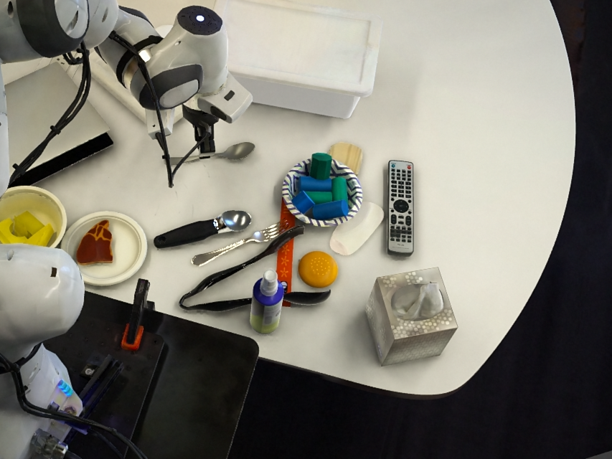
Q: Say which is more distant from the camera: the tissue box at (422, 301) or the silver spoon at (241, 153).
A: the silver spoon
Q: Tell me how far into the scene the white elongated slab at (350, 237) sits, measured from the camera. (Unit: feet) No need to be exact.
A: approx. 5 feet
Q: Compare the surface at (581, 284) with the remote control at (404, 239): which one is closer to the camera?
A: the remote control at (404, 239)
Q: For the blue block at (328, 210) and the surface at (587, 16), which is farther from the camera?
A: the surface at (587, 16)
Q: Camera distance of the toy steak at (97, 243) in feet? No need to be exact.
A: approx. 5 feet
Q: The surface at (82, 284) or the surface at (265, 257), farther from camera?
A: the surface at (265, 257)
